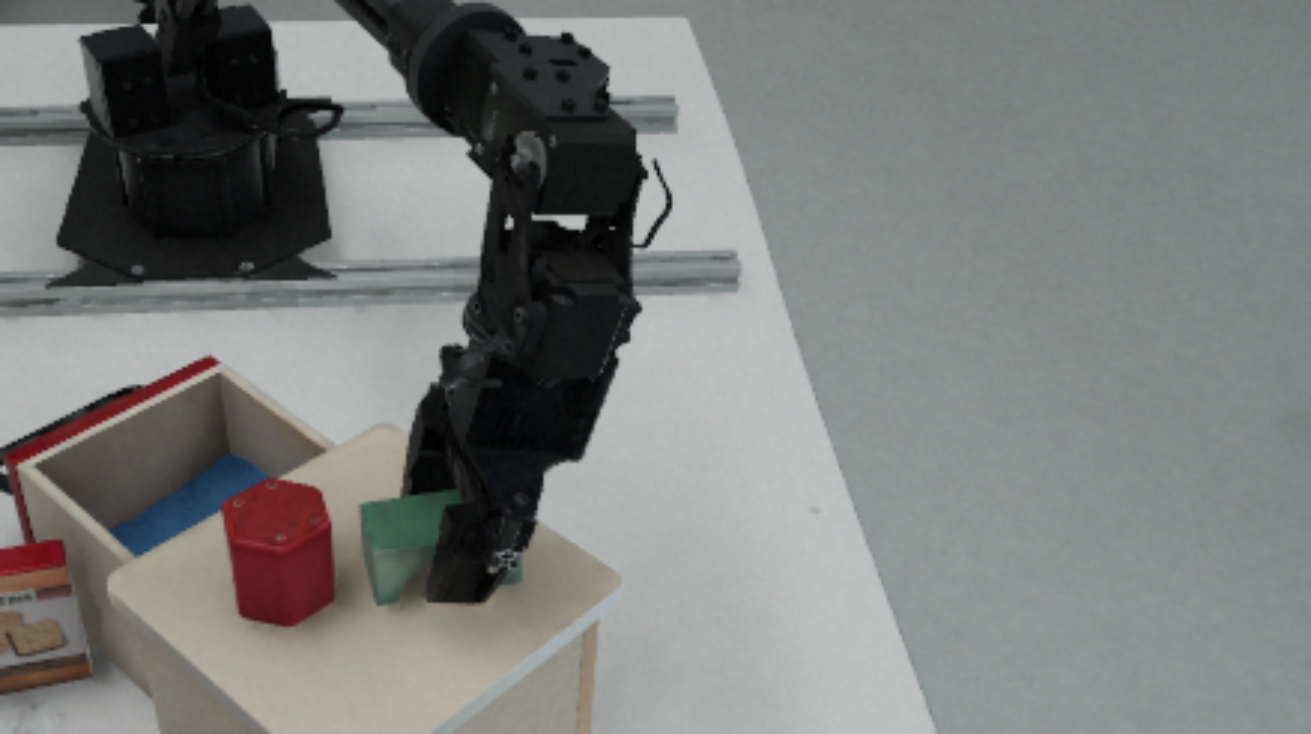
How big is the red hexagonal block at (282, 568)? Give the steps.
Physical size ≈ 5.8 cm
Edges: (270, 477), (290, 626)
Apparent size = √((290 − 270)² + (626 − 477)²) = 150 px
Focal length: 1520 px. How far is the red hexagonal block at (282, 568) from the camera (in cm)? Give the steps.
Depth = focal length × physical size / apparent size = 1520 × 5.8 / 150 = 58.8 cm
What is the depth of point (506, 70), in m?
0.500
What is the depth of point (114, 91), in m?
0.859
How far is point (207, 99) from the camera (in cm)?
88.2
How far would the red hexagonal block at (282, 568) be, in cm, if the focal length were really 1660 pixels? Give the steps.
Depth = focal length × physical size / apparent size = 1660 × 5.8 / 150 = 64.2 cm
